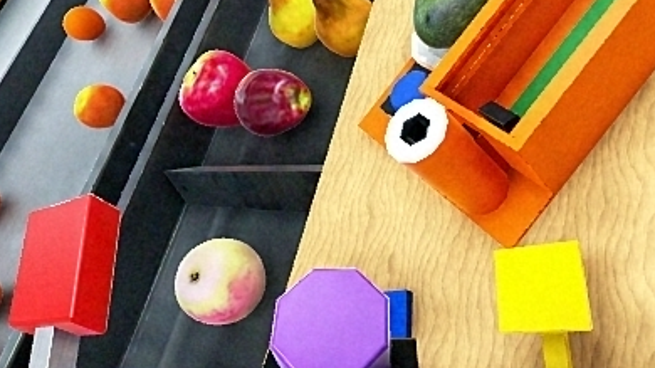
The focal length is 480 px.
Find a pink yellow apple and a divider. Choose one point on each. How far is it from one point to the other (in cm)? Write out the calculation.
Pink yellow apple: pixel (209, 271), depth ≈ 43.5 cm
Divider: pixel (261, 180), depth ≈ 50.3 cm
Gap in the image plane ≈ 8.0 cm
Depth gap = 50.3 - 43.5 = 6.8 cm
Distance = √(gap in the image plane² + depth gap²) = √(8.0² + 6.8²) = 10.5 cm
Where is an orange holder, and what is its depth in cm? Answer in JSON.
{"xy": [560, 47], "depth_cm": 30.9}
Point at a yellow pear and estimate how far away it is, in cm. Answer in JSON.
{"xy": [301, 34], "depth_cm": 59.7}
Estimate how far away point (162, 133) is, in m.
0.605
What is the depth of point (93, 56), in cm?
107.7
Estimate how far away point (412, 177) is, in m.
0.333
